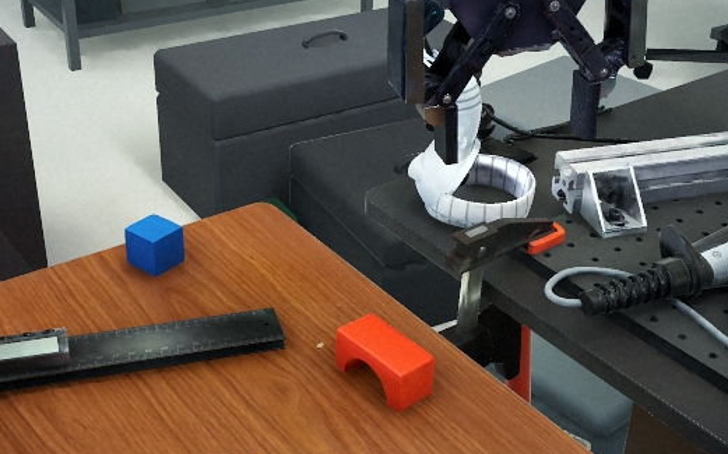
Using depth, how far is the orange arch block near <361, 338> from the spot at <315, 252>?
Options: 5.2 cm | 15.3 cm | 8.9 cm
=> 15.3 cm
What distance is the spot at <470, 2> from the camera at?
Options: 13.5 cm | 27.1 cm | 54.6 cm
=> 54.6 cm
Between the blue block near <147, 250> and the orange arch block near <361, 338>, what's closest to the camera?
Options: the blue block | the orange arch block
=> the orange arch block
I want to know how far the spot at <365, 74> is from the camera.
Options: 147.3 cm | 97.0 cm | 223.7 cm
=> 223.7 cm
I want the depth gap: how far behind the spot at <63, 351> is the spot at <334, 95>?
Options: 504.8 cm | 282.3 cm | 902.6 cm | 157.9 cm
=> 157.9 cm
